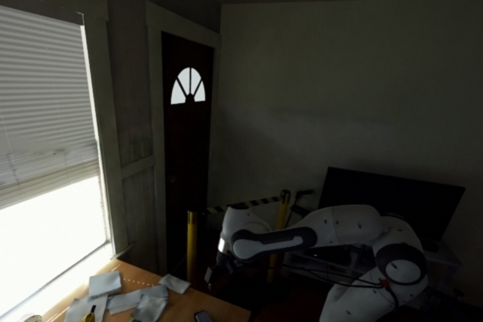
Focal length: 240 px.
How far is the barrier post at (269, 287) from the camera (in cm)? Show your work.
Physical size ≈ 34.5 cm
Edge pixels: (257, 272), (280, 300)
Size in the image = √((280 − 257)² + (300 − 272)²) = 36 px
Distance from the camera = focal length × physical size / size in the image = 240 × 34.5 / 36 = 230.0 cm
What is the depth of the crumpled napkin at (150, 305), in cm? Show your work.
Physical size ≈ 14.5 cm
Edge pixels: (140, 321), (156, 297)
Size in the image = √((156 − 140)² + (321 − 297)²) = 29 px
Distance from the camera = focal length × physical size / size in the image = 240 × 14.5 / 29 = 120.0 cm
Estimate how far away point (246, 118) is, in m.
2.51
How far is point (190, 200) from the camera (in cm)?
250.5
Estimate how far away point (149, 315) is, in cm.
115.0
